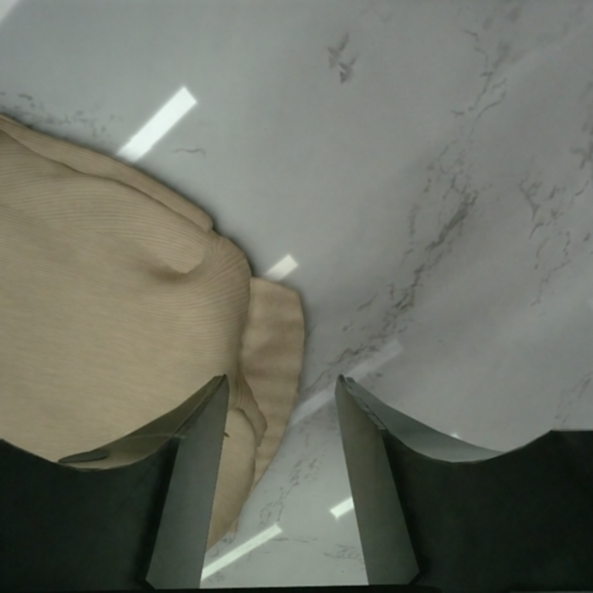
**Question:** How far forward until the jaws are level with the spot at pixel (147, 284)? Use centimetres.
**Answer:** 2.4 cm

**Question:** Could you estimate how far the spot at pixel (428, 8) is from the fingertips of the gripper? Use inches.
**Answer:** 5.4 in

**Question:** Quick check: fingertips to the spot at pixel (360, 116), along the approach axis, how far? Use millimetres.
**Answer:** 54 mm

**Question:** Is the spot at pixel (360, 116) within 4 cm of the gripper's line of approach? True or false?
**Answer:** False

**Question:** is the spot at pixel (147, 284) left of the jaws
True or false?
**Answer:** True

